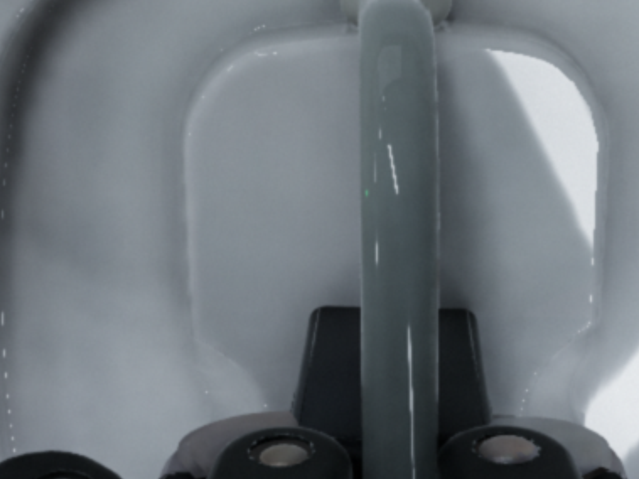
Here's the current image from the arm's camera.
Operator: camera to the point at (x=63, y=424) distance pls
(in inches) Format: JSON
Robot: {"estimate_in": 6.4}
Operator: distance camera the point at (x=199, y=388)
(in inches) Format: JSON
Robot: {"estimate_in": 6.3}
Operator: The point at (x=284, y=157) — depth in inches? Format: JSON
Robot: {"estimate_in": 5.6}
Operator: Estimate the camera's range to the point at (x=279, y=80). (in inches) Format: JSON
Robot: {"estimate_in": 5.5}
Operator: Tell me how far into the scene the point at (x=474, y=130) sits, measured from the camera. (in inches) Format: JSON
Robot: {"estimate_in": 5.6}
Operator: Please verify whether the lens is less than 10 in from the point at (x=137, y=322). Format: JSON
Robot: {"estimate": true}
